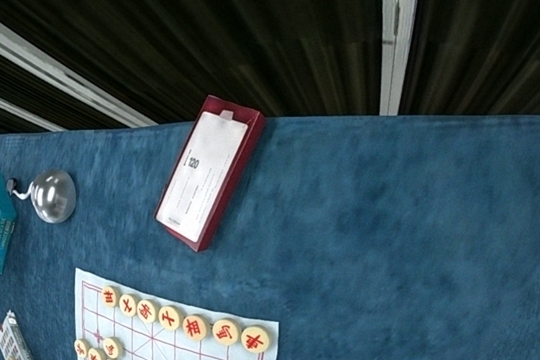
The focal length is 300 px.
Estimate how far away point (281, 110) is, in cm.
50.4
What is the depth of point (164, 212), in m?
0.260
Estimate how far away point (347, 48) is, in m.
0.361
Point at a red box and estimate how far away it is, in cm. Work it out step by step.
Location: (200, 203)
Edge pixels: (177, 236), (237, 105)
Span in pixels = sqrt((237 - 177)^2 + (236 - 105)^2) = 144 px
True span ≈ 13.2 cm
Distance from the camera = focal length * true span / span in pixels = 300 * 13.2 / 144 = 27.5 cm
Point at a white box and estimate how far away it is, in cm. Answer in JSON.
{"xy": [10, 328], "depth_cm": 28.6}
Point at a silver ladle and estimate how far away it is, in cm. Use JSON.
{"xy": [48, 198], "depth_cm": 30.0}
